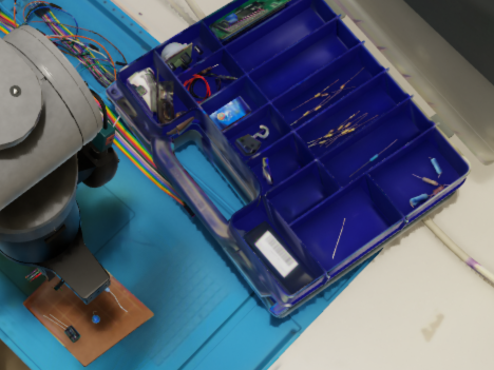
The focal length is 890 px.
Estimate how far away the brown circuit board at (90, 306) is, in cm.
76.3
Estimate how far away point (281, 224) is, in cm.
72.1
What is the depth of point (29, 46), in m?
0.482
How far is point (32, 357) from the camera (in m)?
0.749
